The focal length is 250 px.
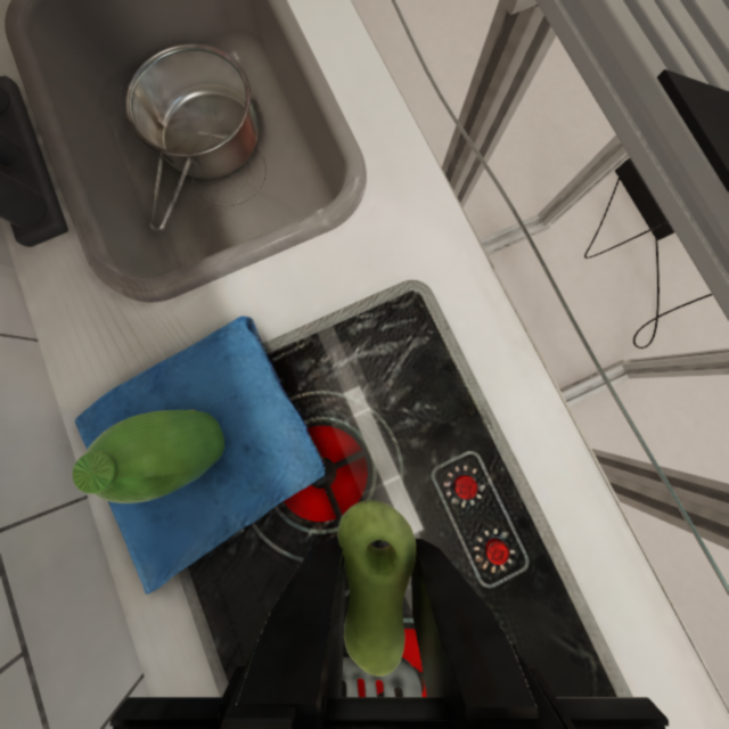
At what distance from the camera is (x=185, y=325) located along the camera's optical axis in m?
0.15

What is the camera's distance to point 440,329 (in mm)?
145

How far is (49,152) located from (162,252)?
7.0 cm

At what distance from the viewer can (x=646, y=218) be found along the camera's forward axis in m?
0.71

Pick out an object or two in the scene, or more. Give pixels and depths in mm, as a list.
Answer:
- blue cloth [178, 534]: 128 mm
- spatula [384, 586]: 73 mm
- silver metal pot [219, 117]: 222 mm

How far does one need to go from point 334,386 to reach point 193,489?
91 mm

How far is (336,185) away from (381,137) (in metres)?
0.04

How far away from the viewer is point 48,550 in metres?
0.12

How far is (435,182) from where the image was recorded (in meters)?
0.16

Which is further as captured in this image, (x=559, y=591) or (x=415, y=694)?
(x=559, y=591)

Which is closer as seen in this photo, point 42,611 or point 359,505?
point 359,505

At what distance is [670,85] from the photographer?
0.341 ft

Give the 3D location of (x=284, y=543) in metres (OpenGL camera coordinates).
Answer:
(-0.043, -0.096, -0.133)

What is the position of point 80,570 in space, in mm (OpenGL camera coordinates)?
(-143, -103, -125)

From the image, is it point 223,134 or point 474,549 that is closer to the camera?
point 474,549

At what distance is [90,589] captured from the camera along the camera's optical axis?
125 millimetres

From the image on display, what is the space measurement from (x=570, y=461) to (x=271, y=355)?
181 millimetres

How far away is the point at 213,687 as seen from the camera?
0.427ft
